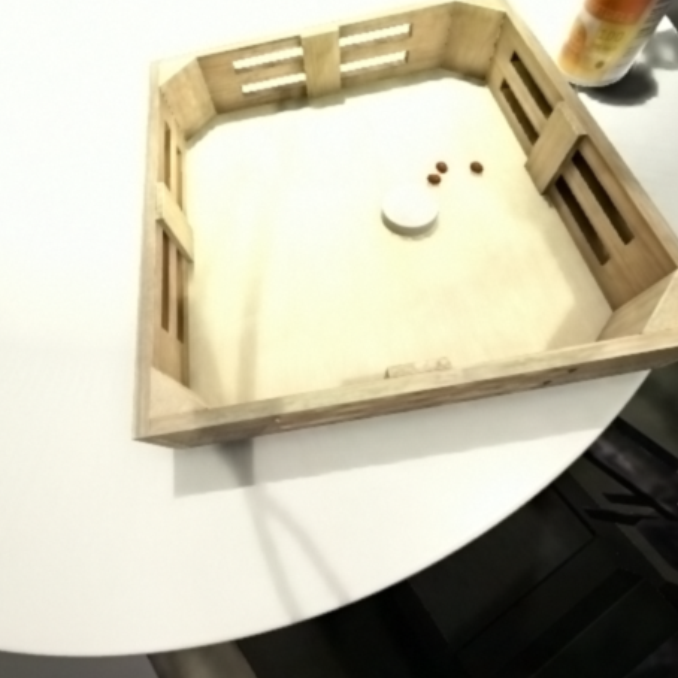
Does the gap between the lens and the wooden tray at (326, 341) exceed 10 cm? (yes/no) Yes
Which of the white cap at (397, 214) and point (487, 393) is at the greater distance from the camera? The white cap at (397, 214)
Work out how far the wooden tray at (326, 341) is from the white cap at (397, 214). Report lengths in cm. 10.4 cm
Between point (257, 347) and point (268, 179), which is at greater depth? Point (268, 179)
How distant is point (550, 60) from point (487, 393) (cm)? 22.7 cm
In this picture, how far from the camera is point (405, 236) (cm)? 26.0 cm
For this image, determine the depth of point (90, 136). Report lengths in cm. 31.7 cm
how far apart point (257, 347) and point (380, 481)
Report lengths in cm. 10.8 cm
